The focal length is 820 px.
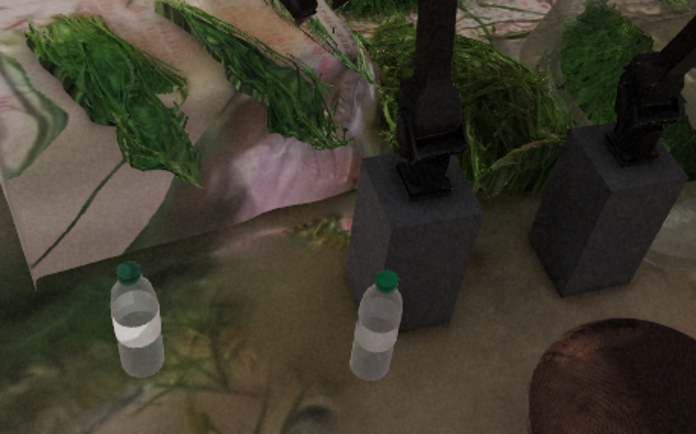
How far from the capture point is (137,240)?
1.337 metres

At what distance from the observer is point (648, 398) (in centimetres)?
109.0

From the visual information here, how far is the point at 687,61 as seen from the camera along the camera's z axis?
3.603 ft

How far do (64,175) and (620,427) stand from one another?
2.829ft

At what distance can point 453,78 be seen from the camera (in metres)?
1.504

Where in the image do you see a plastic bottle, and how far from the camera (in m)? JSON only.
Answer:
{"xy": [137, 355], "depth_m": 1.203}

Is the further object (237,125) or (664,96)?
(237,125)

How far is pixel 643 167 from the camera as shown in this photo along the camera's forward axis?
125.5 cm

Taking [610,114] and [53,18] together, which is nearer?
[53,18]

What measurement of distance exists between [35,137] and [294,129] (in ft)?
1.195

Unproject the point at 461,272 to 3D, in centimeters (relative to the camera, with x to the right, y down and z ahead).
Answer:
(17.4, 8.5, 126.0)

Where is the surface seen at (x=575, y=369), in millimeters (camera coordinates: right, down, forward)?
(308, 207, 1110)

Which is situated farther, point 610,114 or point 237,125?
point 610,114

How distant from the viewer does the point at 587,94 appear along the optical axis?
1.652m

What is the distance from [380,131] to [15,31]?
24.19 inches

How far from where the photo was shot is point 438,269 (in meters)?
1.235

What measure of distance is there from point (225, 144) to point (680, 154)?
925 mm

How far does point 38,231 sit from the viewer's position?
126.0 cm
